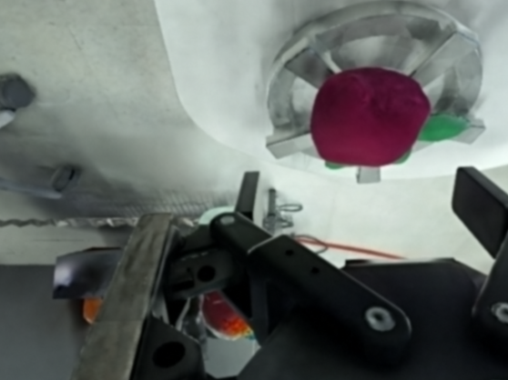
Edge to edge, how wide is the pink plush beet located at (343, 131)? roughly 47mm
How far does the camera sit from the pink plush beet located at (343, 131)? roughly 155mm
